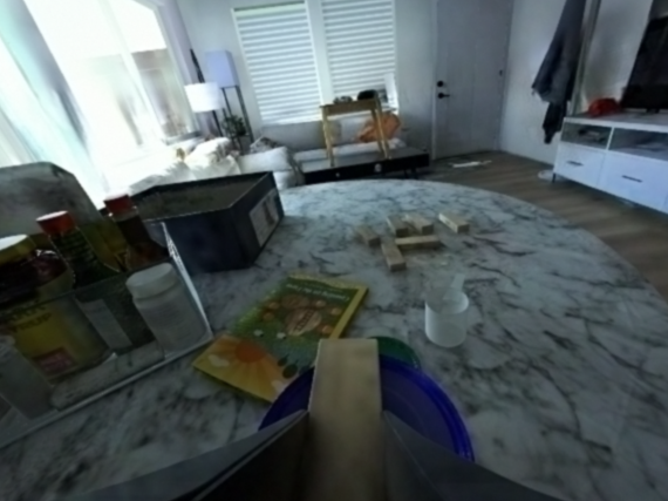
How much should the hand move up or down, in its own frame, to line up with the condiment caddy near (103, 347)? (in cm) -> 10.9 down
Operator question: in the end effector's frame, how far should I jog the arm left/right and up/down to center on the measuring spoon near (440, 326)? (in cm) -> 8.9 right, 9.2 down
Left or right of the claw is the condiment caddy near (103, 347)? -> left
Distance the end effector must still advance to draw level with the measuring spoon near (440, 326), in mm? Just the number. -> 179
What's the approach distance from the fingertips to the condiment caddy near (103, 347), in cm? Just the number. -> 16.7
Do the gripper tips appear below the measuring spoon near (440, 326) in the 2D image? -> yes
